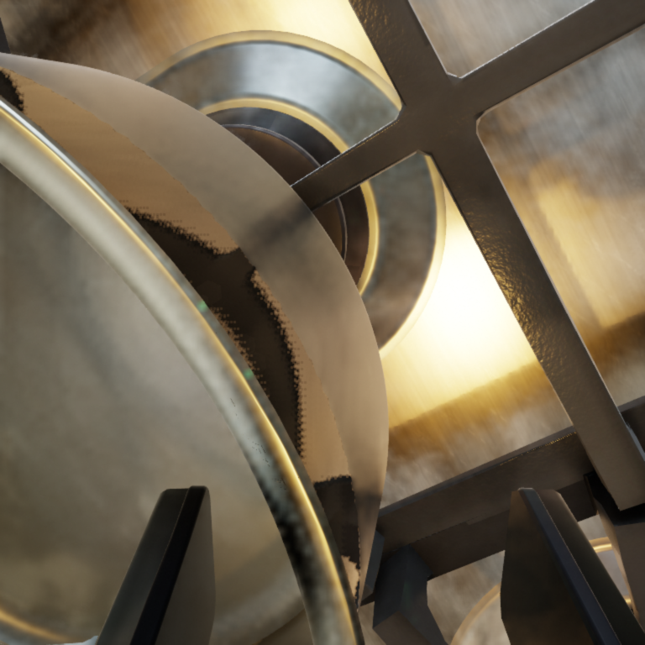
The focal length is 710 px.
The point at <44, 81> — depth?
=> 4.0 inches.
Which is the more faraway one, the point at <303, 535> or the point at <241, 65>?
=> The point at <241, 65>.
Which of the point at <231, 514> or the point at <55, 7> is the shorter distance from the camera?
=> The point at <231, 514>.
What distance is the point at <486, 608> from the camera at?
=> 10.7 inches.
